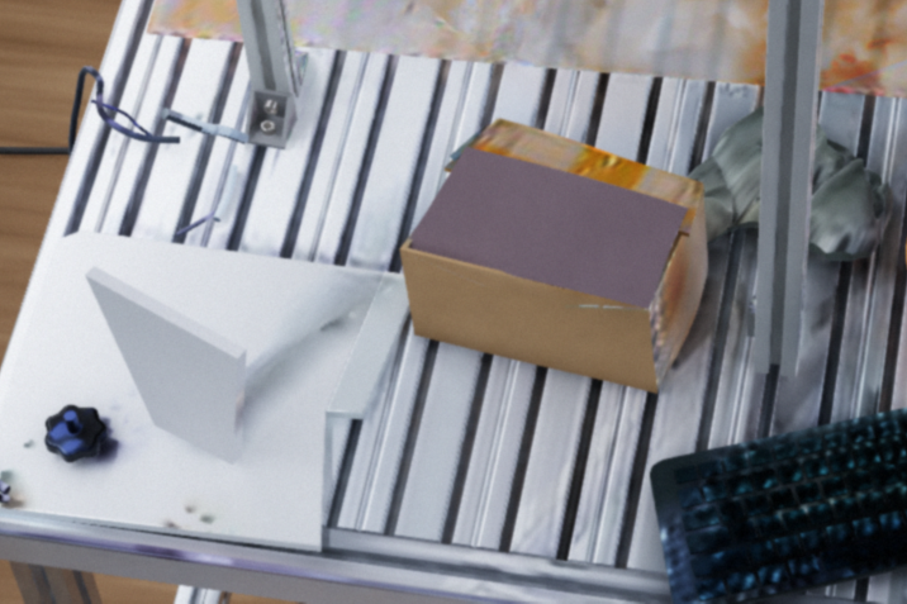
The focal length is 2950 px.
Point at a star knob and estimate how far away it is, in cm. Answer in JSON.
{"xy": [80, 426], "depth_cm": 201.6}
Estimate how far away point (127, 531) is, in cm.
199.7
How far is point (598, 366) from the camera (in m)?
2.041
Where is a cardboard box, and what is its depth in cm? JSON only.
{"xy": [611, 261], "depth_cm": 196.3}
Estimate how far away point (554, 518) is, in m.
1.992
